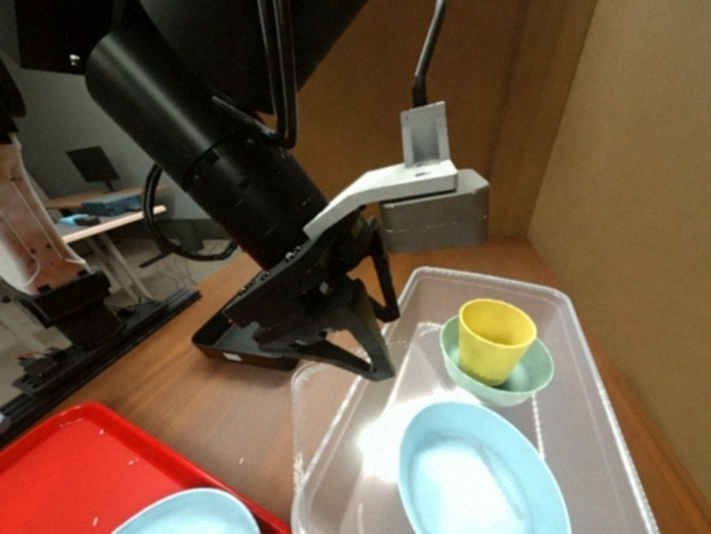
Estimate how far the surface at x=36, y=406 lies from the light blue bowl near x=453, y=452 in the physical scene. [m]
About 0.556 metres, straight-line.

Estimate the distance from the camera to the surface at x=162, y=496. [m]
That's 0.235 metres.

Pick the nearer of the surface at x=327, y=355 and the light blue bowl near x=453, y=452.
The nearer one is the surface at x=327, y=355.

